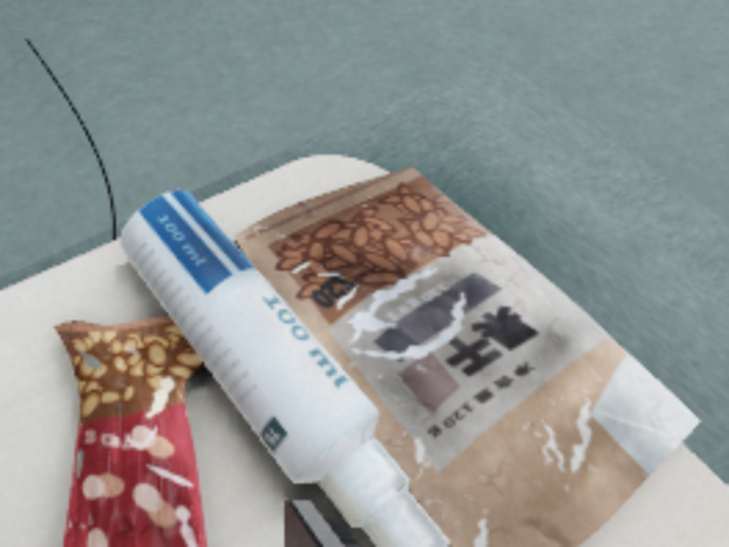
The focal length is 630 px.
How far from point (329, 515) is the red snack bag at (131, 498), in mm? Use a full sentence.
As the crow flies, the red snack bag at (131, 498) to point (329, 515) is 85 millimetres.
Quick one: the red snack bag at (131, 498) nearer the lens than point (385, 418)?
yes
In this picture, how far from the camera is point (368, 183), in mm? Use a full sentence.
Relative to the camera, point (368, 183) sits at a depth of 382 millimetres.
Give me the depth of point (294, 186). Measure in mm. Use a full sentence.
The z-distance from the camera to point (294, 186) is 372 millimetres.
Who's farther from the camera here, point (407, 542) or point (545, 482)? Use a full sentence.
Of point (407, 542) and point (545, 482), the more remote from the camera is point (545, 482).
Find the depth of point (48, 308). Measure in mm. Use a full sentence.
Point (48, 308) sits 286 millimetres from the camera.
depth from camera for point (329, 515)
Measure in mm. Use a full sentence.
Point (329, 515) lies at roughly 292 millimetres from the camera.
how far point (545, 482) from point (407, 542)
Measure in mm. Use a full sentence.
Measured point to point, point (545, 482) and point (407, 542) are 77 millimetres apart.
